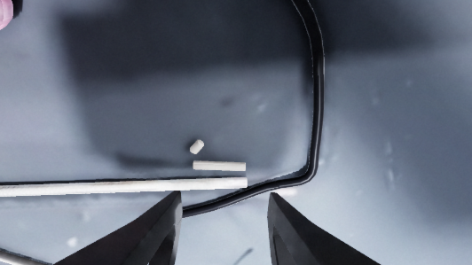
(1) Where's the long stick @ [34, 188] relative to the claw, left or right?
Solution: left
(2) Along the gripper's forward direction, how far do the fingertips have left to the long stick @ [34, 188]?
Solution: 24 millimetres
